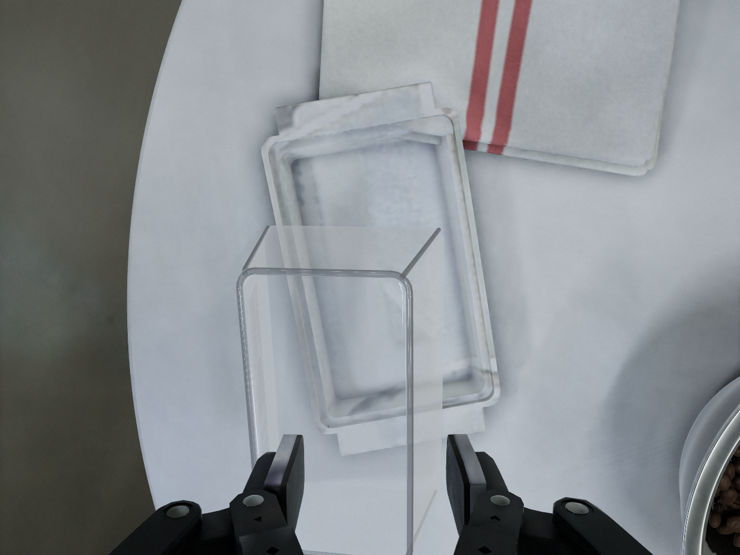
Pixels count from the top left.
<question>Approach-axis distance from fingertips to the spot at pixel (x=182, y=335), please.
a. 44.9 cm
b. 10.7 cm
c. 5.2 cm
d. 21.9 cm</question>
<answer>b. 10.7 cm</answer>
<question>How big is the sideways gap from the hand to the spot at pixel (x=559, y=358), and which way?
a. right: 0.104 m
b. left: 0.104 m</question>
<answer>a. right: 0.104 m</answer>
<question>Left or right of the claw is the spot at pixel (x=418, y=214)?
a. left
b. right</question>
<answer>b. right</answer>
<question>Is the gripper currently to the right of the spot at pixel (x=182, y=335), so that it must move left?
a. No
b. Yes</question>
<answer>b. Yes</answer>
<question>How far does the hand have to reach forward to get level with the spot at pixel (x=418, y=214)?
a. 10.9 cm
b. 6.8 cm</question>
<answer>a. 10.9 cm</answer>
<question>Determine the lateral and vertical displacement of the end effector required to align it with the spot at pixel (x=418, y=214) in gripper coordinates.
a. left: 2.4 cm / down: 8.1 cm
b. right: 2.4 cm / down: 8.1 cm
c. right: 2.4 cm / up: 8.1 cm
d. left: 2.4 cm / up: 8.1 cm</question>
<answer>c. right: 2.4 cm / up: 8.1 cm</answer>
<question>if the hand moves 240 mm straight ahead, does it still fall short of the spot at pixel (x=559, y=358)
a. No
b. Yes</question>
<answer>a. No</answer>
